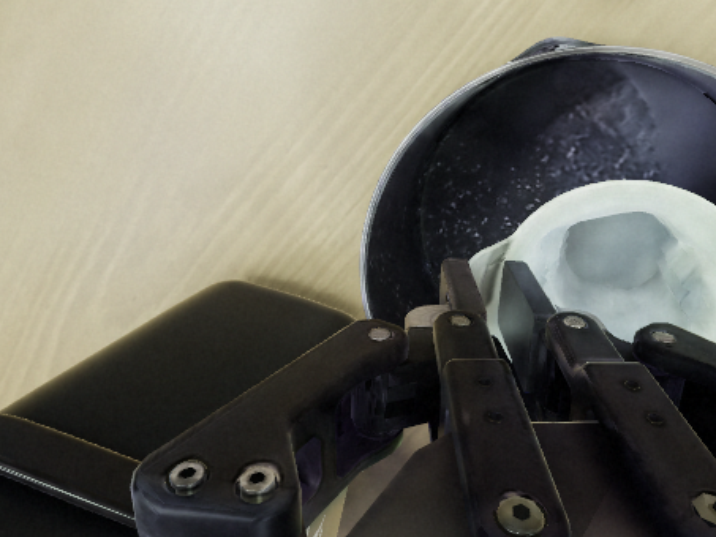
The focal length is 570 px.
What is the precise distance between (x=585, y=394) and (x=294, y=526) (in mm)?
54

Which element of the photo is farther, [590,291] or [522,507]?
[590,291]

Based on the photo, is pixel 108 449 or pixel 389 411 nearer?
pixel 389 411

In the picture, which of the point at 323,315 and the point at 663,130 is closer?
the point at 663,130

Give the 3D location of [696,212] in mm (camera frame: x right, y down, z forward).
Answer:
(92, -15, 144)

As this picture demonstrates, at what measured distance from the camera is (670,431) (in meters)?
0.08

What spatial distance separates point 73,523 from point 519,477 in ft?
0.46

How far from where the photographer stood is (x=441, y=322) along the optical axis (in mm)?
124

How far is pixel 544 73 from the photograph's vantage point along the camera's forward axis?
235 mm

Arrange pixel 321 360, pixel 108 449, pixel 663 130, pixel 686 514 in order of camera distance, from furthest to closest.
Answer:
pixel 663 130
pixel 108 449
pixel 321 360
pixel 686 514

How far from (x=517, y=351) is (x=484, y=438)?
6.9 cm

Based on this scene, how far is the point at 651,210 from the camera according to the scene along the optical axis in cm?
15.9

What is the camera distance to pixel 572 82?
23.3cm

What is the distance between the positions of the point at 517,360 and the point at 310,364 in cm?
6.4

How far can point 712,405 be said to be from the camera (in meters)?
0.12

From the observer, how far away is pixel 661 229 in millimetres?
194

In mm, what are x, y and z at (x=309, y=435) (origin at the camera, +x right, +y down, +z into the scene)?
(-8, 28, 101)

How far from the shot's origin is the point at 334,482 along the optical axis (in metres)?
0.11

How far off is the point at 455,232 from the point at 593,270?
0.08 metres

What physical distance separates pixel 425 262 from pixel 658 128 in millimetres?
124

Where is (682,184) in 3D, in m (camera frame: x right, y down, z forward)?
(0.143, -0.037, 0.233)

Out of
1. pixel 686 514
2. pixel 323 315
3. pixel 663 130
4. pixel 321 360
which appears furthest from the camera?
pixel 323 315

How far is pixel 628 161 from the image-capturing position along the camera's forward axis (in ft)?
0.78
